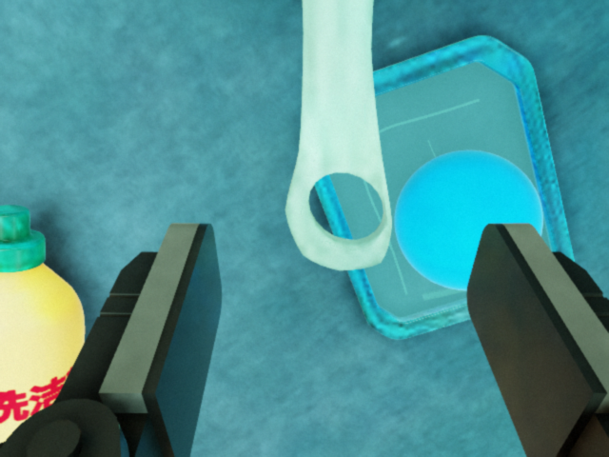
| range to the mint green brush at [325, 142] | 10.9 cm. |
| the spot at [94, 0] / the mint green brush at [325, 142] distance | 16.9 cm. |
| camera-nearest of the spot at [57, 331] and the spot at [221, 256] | The spot at [57, 331]. |
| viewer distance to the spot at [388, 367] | 27.6 cm. |
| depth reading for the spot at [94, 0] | 21.4 cm. |
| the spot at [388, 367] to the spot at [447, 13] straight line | 19.1 cm. |
